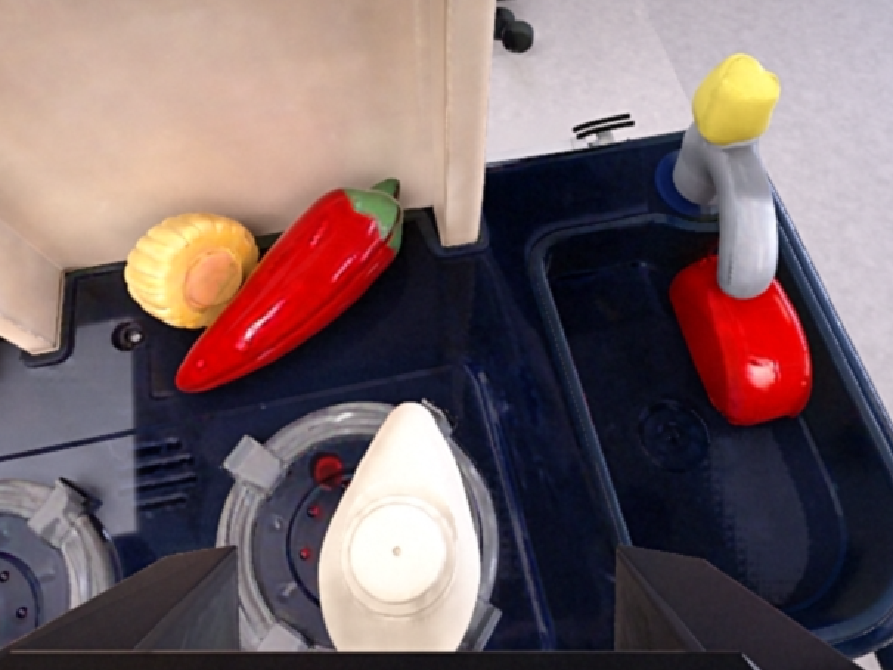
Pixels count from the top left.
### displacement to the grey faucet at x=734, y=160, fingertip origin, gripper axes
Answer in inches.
3.5 inches right, 3.3 inches up, 4.4 inches forward

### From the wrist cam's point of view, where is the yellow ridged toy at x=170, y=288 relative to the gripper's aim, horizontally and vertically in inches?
3.1 inches left, 1.8 inches up

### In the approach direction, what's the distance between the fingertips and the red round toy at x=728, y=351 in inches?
4.9 inches

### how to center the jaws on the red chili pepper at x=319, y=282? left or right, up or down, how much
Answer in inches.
1.4 inches left, 1.9 inches up

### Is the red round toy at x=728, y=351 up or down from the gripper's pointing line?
Up

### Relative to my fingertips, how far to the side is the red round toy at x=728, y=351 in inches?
3.8 inches right

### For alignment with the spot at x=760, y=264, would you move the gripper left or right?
Right

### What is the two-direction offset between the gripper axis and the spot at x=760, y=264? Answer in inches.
3.6 inches right, 2.1 inches up

